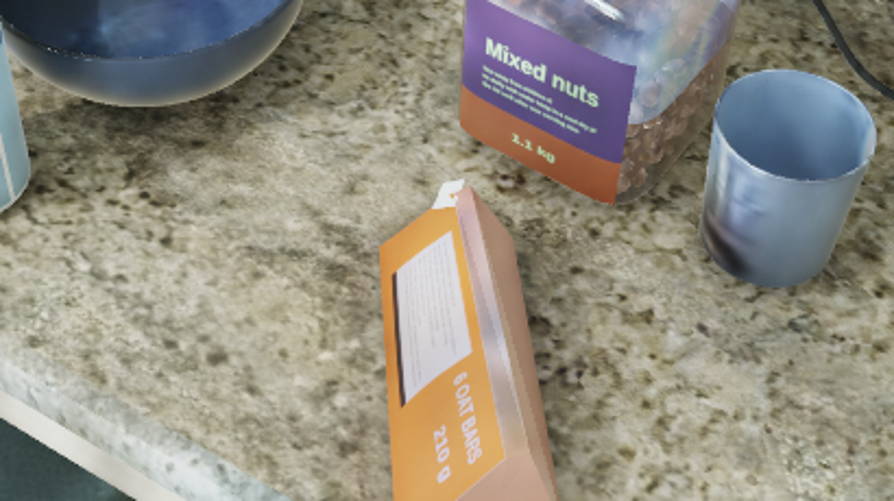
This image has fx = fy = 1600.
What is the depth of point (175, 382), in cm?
75.2
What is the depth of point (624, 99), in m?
0.78
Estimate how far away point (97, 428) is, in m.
0.74
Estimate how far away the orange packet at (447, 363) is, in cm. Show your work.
Real size ≈ 7.1 cm
Edges: (385, 370), (533, 354)
Size in pixels = √((533 − 385)² + (370 − 354)²) = 149 px
Distance from the camera = focal length × real size / size in pixels = 1600 × 7.1 / 149 = 76.2 cm
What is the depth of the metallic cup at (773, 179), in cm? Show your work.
Real size ≈ 10.9 cm
Edges: (733, 276), (817, 74)
Size in pixels = √((817 − 733)² + (276 − 74)²) = 219 px
Distance from the camera = focal length × real size / size in pixels = 1600 × 10.9 / 219 = 79.6 cm
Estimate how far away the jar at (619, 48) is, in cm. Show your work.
Real size ≈ 14.3 cm
Edges: (462, 39), (730, 55)
Size in pixels = √((730 − 462)² + (55 − 39)²) = 268 px
Distance from the camera = focal length × real size / size in pixels = 1600 × 14.3 / 268 = 85.4 cm
